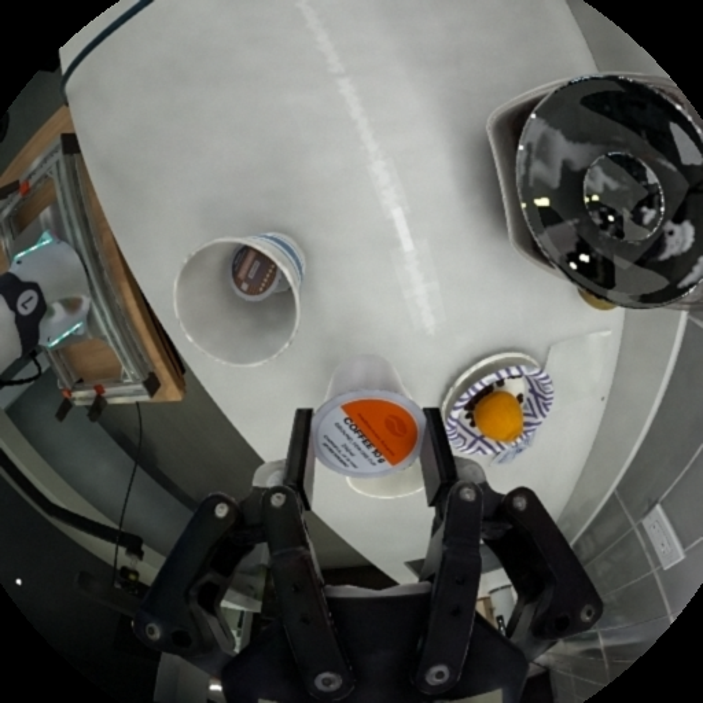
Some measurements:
[request] Tell me how far into the scene the orange at x=496, y=418 sits, measured from the camera.
[reply] 299mm
[request] Is it pixel x=409, y=286 or the coffee pod at x=370, y=413 that's closer to the camera?
[reply] the coffee pod at x=370, y=413
[request] Estimate the distance from the camera to pixel x=320, y=401.
[reply] 351mm
[request] Range to pixel x=133, y=580?
[reply] 254mm
[request] Compute the depth of pixel x=670, y=416 in camera coordinates.
[reply] 219mm
[request] How far does pixel x=176, y=375 lie from the point of view of this shot?
[reply] 465mm
